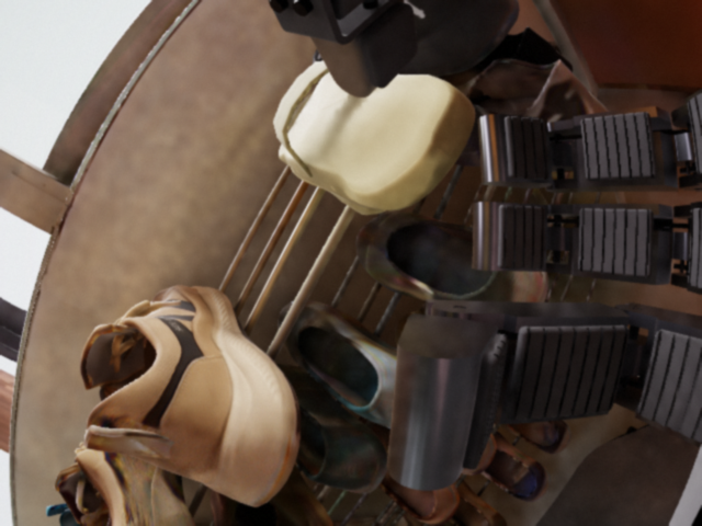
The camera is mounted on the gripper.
Input: Which is more close to camera, the spot at pixel (204, 37) or the tan sneaker at (235, 426)?
Output: the tan sneaker at (235, 426)
Input: How far away does the spot at pixel (403, 158) sit from the point where this was shot?
Output: 13.7cm
Input: Estimate depth: the pale yellow slipper at (347, 141).
Output: 16.5cm
